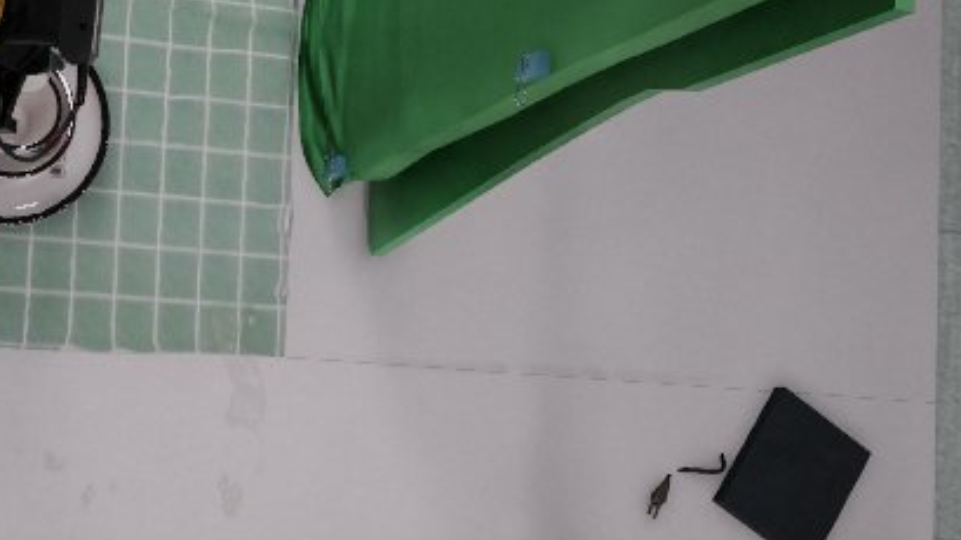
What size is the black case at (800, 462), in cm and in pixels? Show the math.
True size: about 14.1 cm
Endpoints: (761, 535), (825, 417)
Size in the image = sqrt((825 - 761)^2 + (535 - 417)^2) = 134 px
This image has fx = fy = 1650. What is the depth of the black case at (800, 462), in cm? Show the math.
Depth = focal length * true size / size in the image = 1650 * 14.1 / 134 = 173.6 cm
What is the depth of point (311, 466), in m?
1.522
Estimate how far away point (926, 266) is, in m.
1.765
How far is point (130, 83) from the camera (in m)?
1.499
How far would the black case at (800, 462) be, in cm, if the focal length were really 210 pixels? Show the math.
Depth = focal length * true size / size in the image = 210 * 14.1 / 134 = 22.1 cm
